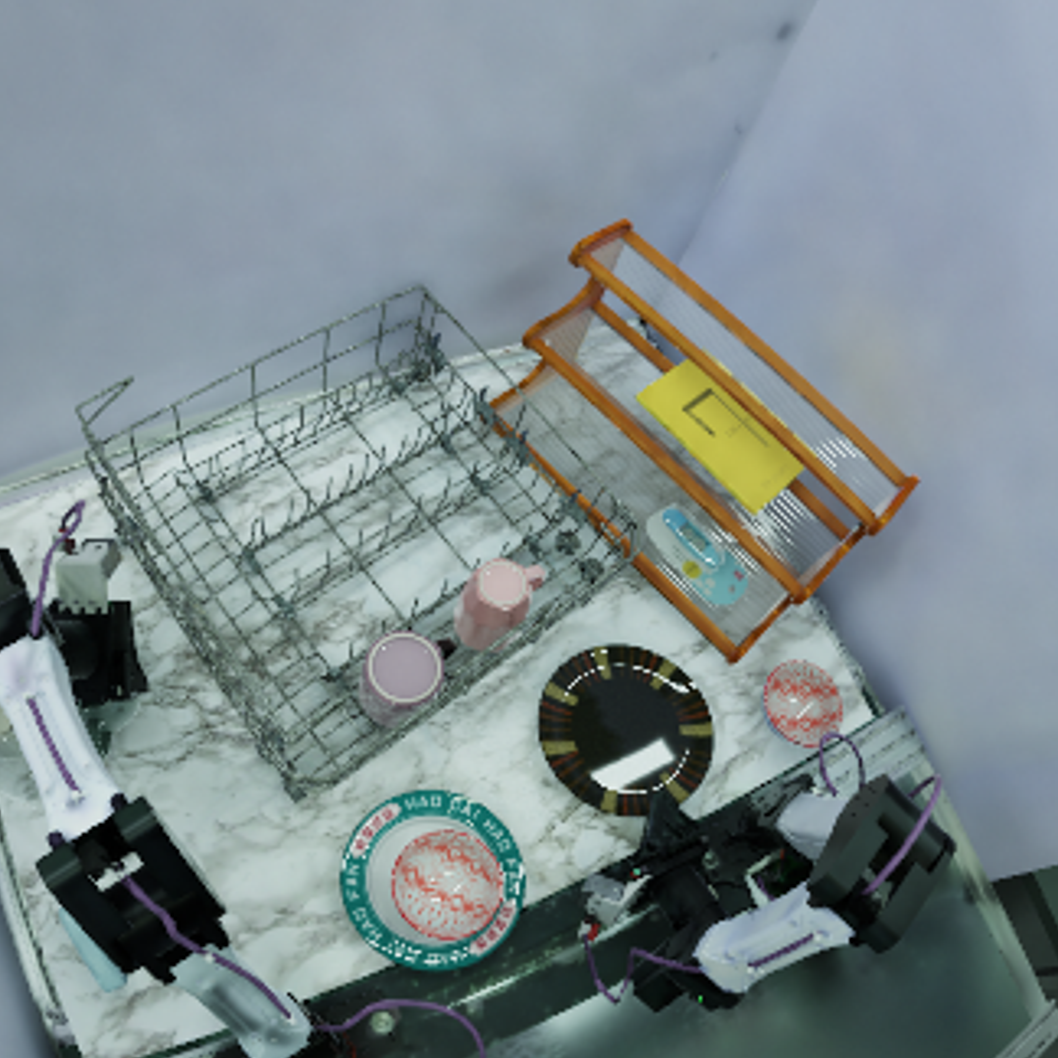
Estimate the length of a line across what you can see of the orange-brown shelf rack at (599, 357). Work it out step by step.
True size ≈ 49.5 cm
Opposite edges: (558, 310), (826, 574)
Size in the image = √((826 − 558)² + (574 − 310)²) = 376 px
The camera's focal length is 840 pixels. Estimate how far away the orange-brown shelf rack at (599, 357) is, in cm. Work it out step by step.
Distance from the camera = focal length × true size ÷ size in the image = 840 × 49.5 ÷ 376 = 110.6 cm
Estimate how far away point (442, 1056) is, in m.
0.80
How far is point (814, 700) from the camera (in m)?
1.08
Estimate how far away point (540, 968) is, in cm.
86.5
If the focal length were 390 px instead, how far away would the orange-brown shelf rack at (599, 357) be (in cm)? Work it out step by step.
Distance from the camera = focal length × true size ÷ size in the image = 390 × 49.5 ÷ 376 = 51.3 cm
